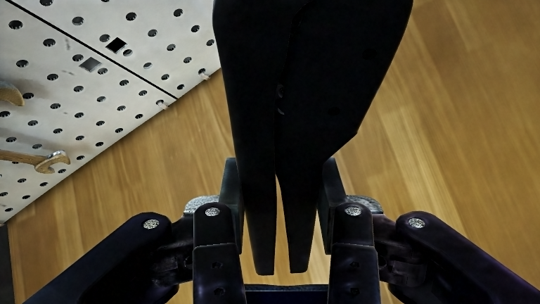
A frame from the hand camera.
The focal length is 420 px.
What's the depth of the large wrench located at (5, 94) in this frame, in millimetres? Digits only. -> 286
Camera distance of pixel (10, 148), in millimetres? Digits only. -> 361
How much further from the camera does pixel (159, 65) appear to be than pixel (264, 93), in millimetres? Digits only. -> 240
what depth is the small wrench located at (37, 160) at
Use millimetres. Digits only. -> 358
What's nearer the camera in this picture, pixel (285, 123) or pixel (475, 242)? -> pixel (285, 123)
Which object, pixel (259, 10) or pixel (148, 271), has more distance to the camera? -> pixel (148, 271)
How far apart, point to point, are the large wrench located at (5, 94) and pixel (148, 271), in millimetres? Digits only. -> 223
